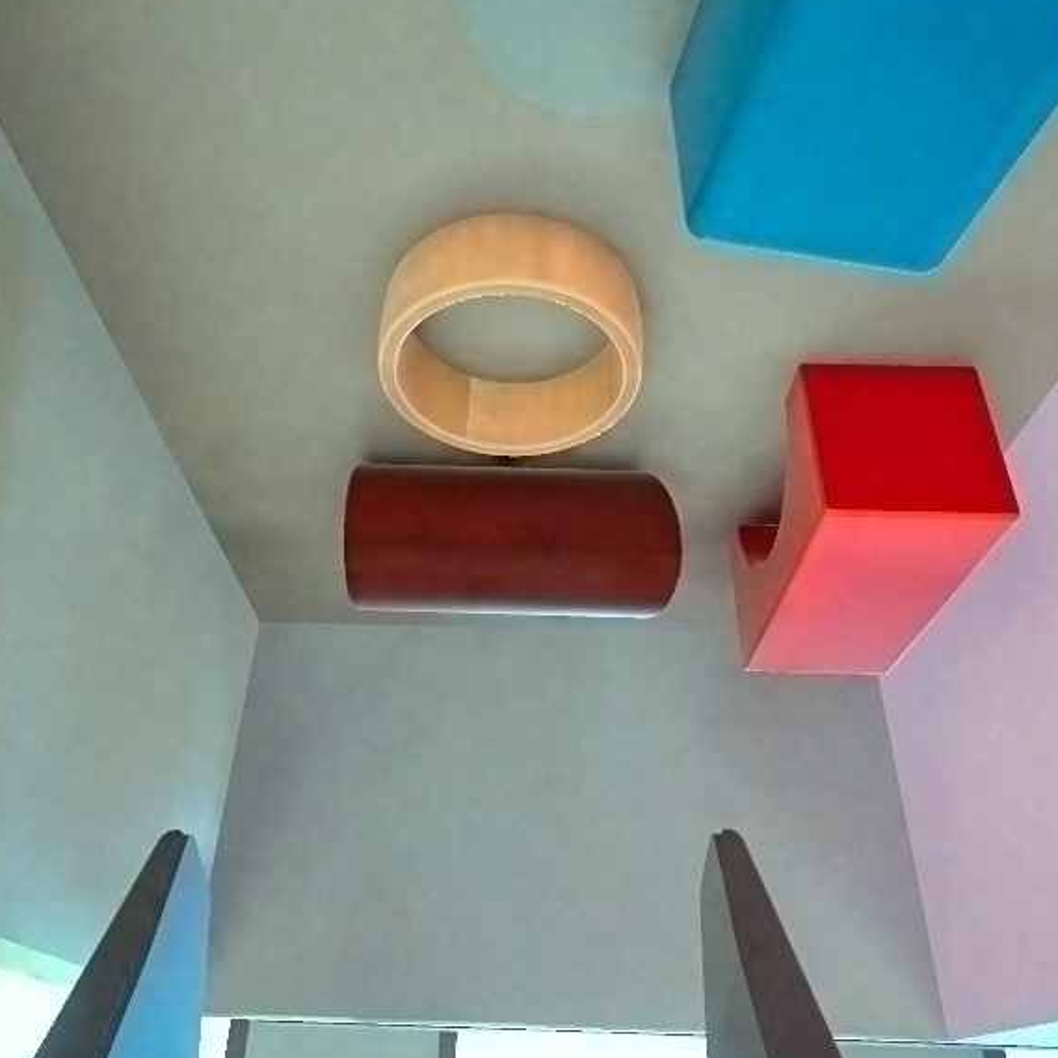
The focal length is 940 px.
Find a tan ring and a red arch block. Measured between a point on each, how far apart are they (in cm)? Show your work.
Tan ring: at (437, 404), depth ≈ 15.4 cm
Red arch block: at (861, 575), depth ≈ 15.5 cm
Offset across the image ≈ 7.5 cm
Depth offset = 15.5 - 15.4 = 0.1 cm
Distance = sqrt(offset across the image^2 + depth offset^2) = sqrt(7.5^2 + 0.1^2) = 7.5 cm
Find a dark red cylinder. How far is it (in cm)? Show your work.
Location: (473, 549)
Opposite edges: (344, 536), (681, 545)
Size in pixels = sqrt((681 - 344)^2 + (545 - 536)^2) = 337 px
Real size ≈ 6.0 cm
Distance = focal length * real size / size in pixels = 940 * 6.0 / 337 = 16.7 cm
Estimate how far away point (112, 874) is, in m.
0.162
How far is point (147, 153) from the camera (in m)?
0.127
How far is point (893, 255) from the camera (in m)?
0.100
